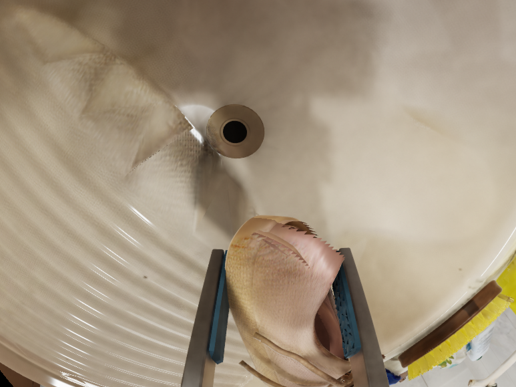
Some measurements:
What is the separation between the fingertips and point (x=203, y=75)? Roughly is fine. -> About 15 cm straight-line.
How far up or down in the gripper frame must the TCP shift to be aligned with point (x=274, y=83)? Roughly is fine. -> It's 7 cm up.
if the hand moves 5.6 cm straight ahead, does it still fall short of point (x=274, y=83)
Answer yes or no. -> yes
